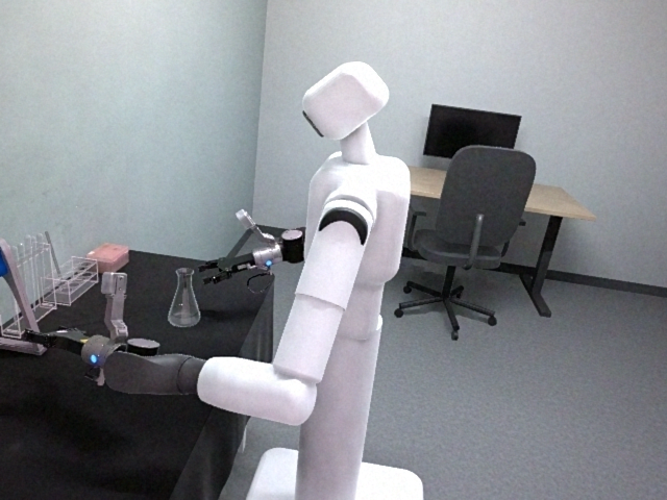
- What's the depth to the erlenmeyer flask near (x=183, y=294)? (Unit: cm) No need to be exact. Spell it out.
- one hundred thirty-six centimetres
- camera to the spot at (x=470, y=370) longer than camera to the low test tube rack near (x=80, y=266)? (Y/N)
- Y
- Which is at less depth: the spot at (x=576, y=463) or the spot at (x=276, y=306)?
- the spot at (x=576, y=463)
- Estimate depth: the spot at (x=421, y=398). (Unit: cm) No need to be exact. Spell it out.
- two hundred forty-two centimetres
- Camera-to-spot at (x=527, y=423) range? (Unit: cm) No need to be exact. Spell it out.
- two hundred thirty-four centimetres
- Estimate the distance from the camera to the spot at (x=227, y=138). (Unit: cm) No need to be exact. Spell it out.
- three hundred nine centimetres
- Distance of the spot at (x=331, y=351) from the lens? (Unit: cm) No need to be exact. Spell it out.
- one hundred sixteen centimetres
